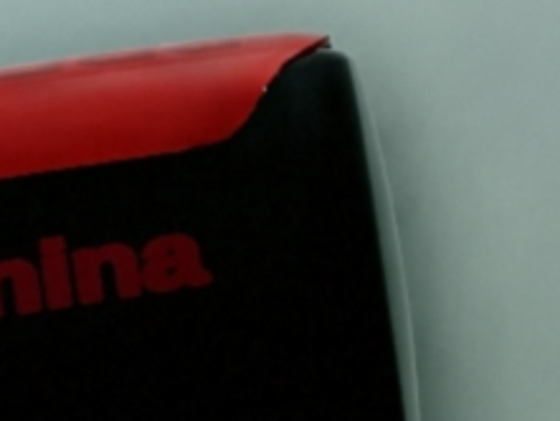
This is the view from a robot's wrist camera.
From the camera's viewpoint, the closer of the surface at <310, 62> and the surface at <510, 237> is the surface at <310, 62>.
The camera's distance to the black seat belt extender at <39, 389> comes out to 10 cm.
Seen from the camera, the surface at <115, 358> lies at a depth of 10 cm.
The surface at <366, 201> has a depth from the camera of 10 cm.
